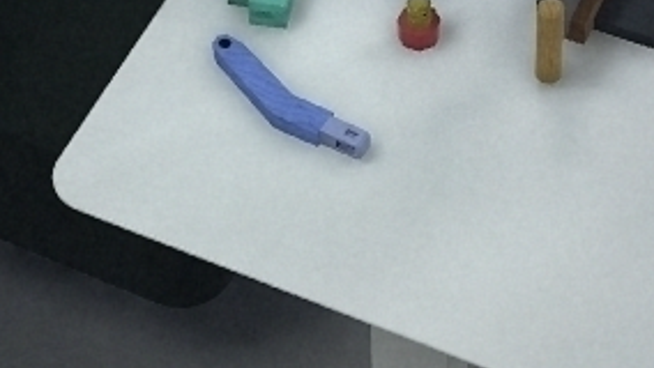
> Camera-wise, the long bar at (627, 5) or the spot at (61, 366), which is closer? Answer in a sentence.
Of the spot at (61, 366) and the long bar at (627, 5), the one nearer the lens is the long bar at (627, 5).
> Camera distance of the spot at (390, 47)? (Unit: meters) No need to be exact. Answer in a sentence.
The spot at (390, 47) is at a depth of 2.9 meters.
> Guess how far the spot at (348, 307) is from the lens. (Unit: meters) No need to be exact. Answer in a sentence.
The camera sees the spot at (348, 307) at a depth of 2.8 meters.
> I need the actual distance from the screw at (422, 28) to the spot at (650, 127), not the on-screen one. (Unit: meters) No need to be exact. Answer in a sentence.
The screw at (422, 28) and the spot at (650, 127) are 0.2 meters apart.
> distance the spot at (61, 366) and the long bar at (627, 5)
(Unit: meters) No need to be exact. Answer in a sentence.
A straight line from the spot at (61, 366) to the long bar at (627, 5) would be 1.0 meters long.
